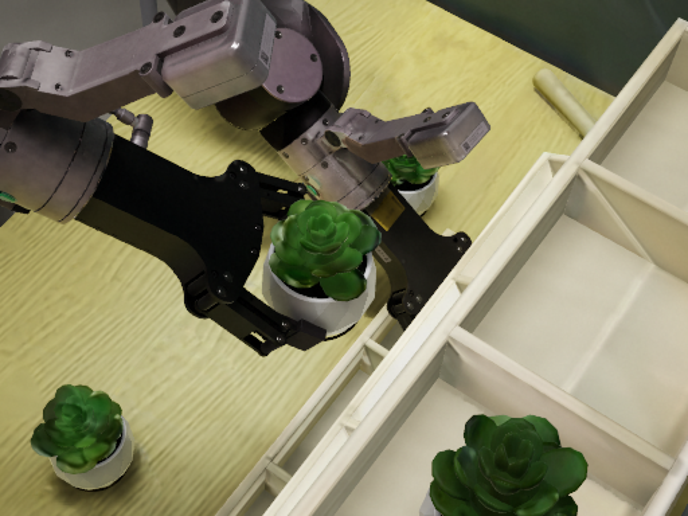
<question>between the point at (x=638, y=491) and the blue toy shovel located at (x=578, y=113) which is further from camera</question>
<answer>the blue toy shovel located at (x=578, y=113)</answer>
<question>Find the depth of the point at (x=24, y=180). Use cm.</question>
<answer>53.6 cm</answer>
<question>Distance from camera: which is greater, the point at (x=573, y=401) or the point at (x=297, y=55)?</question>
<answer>the point at (x=297, y=55)</answer>
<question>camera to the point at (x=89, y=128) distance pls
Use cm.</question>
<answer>55.0 cm</answer>
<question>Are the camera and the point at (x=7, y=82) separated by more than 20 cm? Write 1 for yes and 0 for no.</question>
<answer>1</answer>
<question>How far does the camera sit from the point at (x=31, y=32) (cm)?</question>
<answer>215.9 cm</answer>
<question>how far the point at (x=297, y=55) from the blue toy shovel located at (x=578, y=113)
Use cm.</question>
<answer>37.2 cm</answer>
